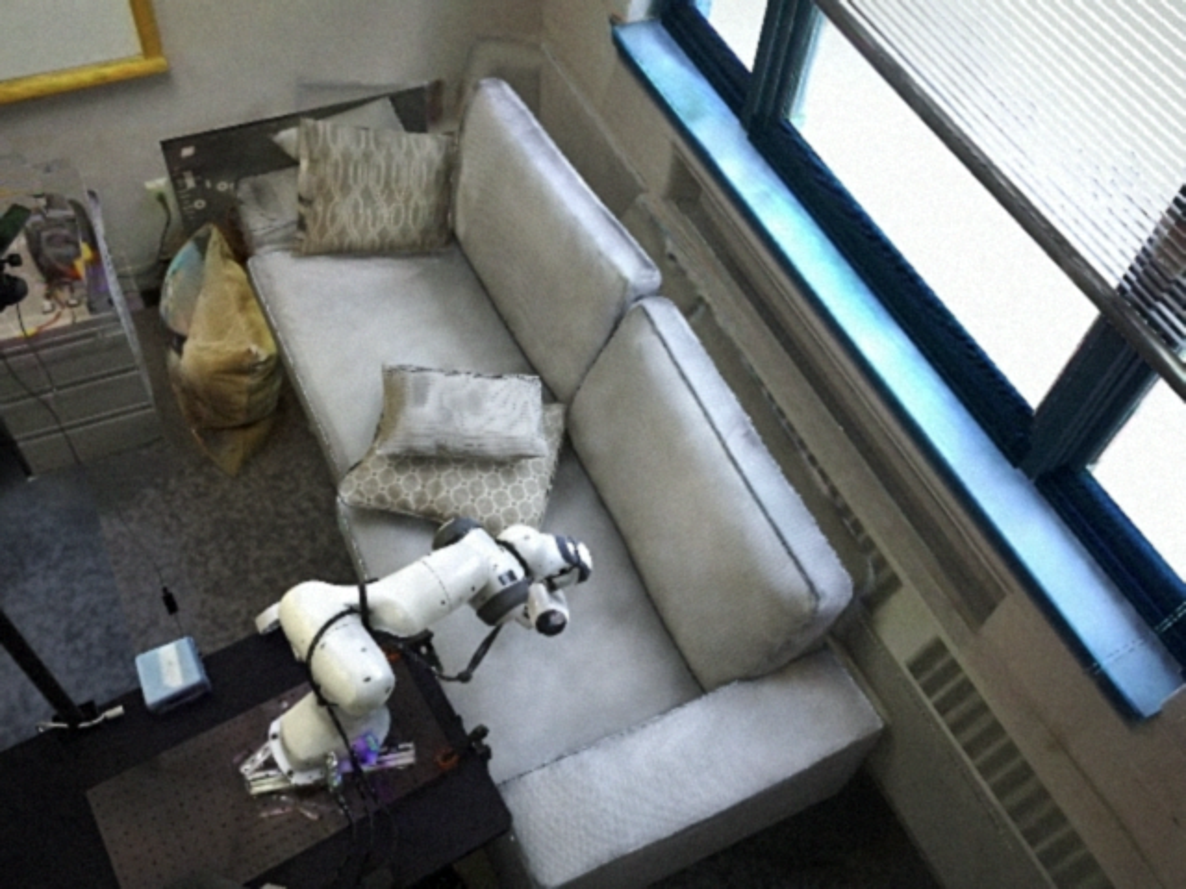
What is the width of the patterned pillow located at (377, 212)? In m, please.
0.43 m
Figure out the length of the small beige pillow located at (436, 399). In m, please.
0.39 m
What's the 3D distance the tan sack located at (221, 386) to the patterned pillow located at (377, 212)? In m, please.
0.67 m
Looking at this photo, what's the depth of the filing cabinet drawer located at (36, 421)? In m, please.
3.14 m
